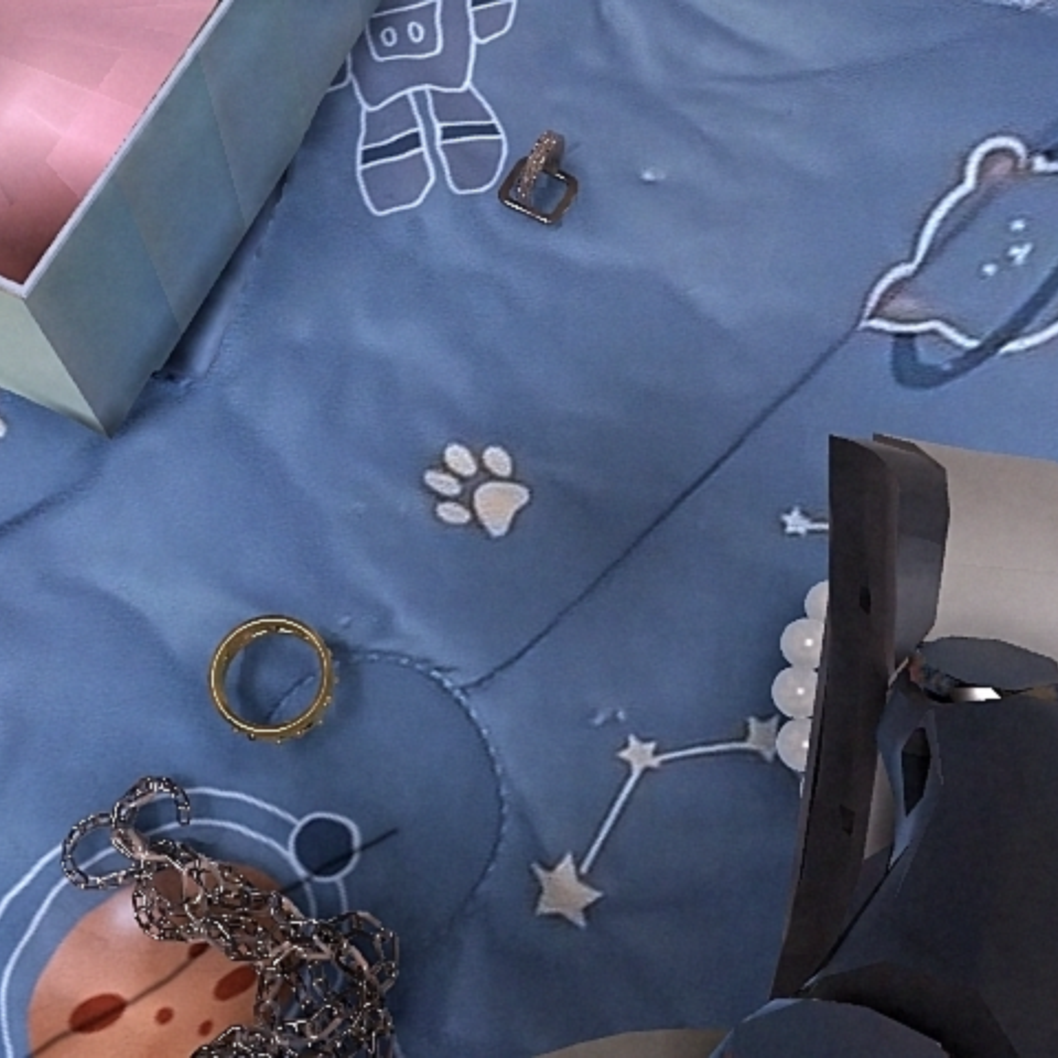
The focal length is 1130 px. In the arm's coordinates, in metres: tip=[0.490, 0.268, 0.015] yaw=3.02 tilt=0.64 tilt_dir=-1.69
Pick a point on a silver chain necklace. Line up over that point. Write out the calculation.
Silver chain necklace: at (369, 997)
Where the gripper would land: (394, 799)
Gap right in the picture ≈ -0.003 m
Gap up in the picture ≈ -0.036 m
Picture right, in the arm's axes = (cos(yaw), sin(yaw)) = (cos(3.02), sin(3.02)) = (-0.993, 0.121)
Picture up, in the arm's axes = (-sin(yaw), cos(yaw)) = (-0.121, -0.993)
Move = gap right × picture right + gap up × picture up = -0.003 × (-0.993, 0.121) + (-0.036) × (-0.121, -0.993) = (0.007, 0.035) m
Target = tip + move = (0.490, 0.268) + (0.007, 0.035) = (0.497, 0.303) m
Distance to move = √(0.007² + 0.035²) = 0.036 m
Lined up already (within 0.02 m)? 0.036 ≥ 0.02, so no
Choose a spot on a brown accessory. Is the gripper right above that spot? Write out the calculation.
Brown accessory: at (545, 153)
Where the gripper would land: (394, 799)
Gap right in the picture ≈ 0.033 m
Gap up in the picture ≈ 0.135 m
Picture right, in the arm's axes = (cos(yaw), sin(yaw)) = (cos(3.02), sin(3.02)) = (-0.993, 0.121)
Picture up, in the arm's axes = (-sin(yaw), cos(yaw)) = (-0.121, -0.993)
Move = gap right × picture right + gap up × picture up = 0.033 × (-0.993, 0.121) + 0.135 × (-0.121, -0.993) = (-0.049, -0.130) m
Target = tip + move = (0.490, 0.268) + (-0.049, -0.130) = (0.441, 0.138) m
Distance to move = √((-0.049)² + (-0.130)²) = 0.139 m
Lined up (within 0.02 m)? 0.139 ≥ 0.02, so no
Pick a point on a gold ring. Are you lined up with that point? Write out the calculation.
Gold ring: at (270, 624)
Where the gripper would land: (394, 799)
Gap right in the picture ≈ -0.023 m
Gap up in the picture ≈ 0.031 m
Picture right, in the arm's axes = (cos(yaw), sin(yaw)) = (cos(3.02), sin(3.02)) = (-0.993, 0.121)
Picture up, in the arm's axes = (-sin(yaw), cos(yaw)) = (-0.121, -0.993)
Move = gap right × picture right + gap up × picture up = -0.023 × (-0.993, 0.121) + 0.031 × (-0.121, -0.993) = (0.019, -0.034) m
Target = tip + move = (0.490, 0.268) + (0.019, -0.034) = (0.509, 0.234) m
Distance to move = √(0.019² + (-0.034)²) = 0.039 m
Lined up (within 0.02 m)? 0.039 ≥ 0.02, so no
